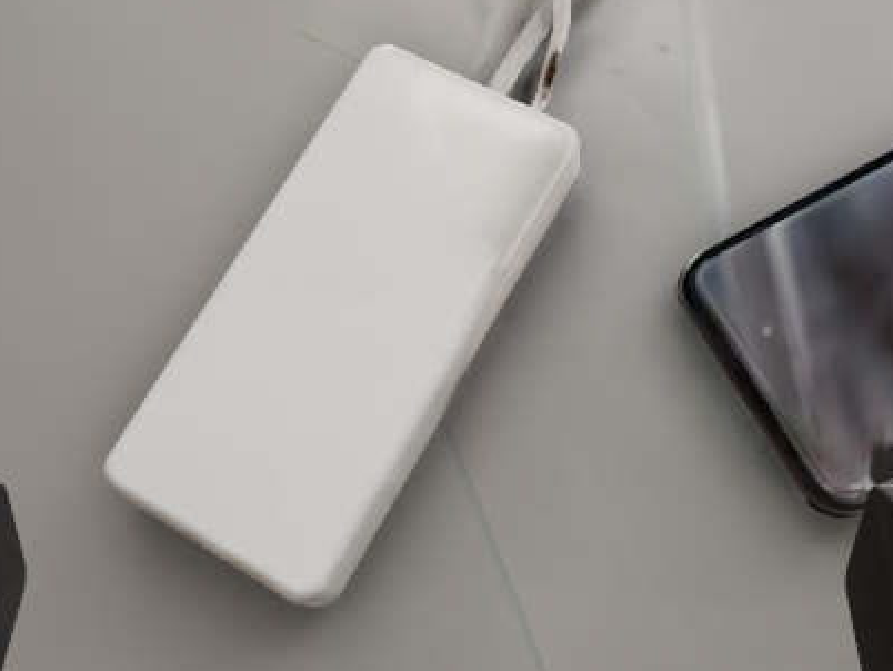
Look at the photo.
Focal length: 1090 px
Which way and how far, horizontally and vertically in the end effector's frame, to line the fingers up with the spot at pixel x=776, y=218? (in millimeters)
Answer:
The gripper should go 86 mm right and 55 mm down.
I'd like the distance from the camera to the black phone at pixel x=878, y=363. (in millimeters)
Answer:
Its depth is about 280 mm.
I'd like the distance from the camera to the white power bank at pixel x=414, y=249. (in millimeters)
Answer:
Its depth is about 290 mm.
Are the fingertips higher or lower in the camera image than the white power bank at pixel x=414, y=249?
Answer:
The fingertips are lower in the camera image.
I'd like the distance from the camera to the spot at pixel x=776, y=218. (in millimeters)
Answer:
Its depth is about 295 mm.
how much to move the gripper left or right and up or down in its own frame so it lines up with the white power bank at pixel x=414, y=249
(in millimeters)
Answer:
Shift 11 mm left and 60 mm down.
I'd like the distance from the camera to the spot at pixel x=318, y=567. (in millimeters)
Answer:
Its depth is about 267 mm.
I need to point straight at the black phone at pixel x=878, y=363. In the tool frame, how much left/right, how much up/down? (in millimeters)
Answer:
Shift 108 mm right and 80 mm down.
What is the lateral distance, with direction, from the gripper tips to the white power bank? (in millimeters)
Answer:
From here, 11 mm left.
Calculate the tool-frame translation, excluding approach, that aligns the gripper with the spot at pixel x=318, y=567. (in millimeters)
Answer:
Adjust 32 mm left and 115 mm down.
